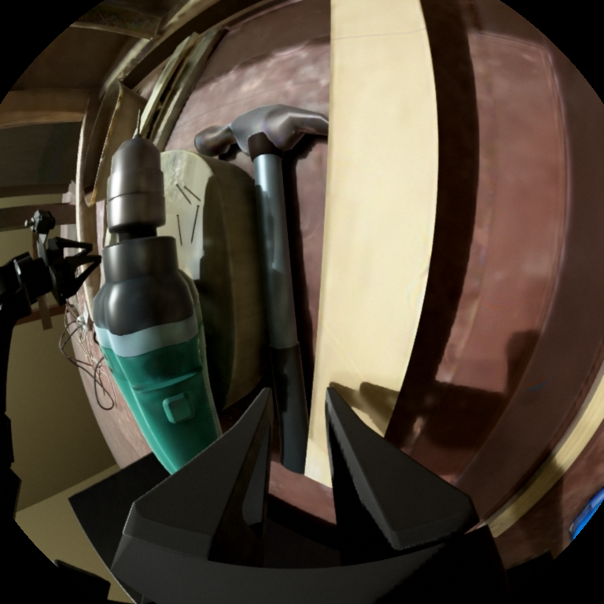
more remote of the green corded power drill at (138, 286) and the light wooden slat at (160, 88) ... light wooden slat
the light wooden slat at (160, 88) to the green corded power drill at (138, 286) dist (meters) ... 0.31
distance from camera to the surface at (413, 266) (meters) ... 0.09
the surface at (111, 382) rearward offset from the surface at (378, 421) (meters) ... 0.50
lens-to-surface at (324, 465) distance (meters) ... 0.16
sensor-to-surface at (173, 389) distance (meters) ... 0.12
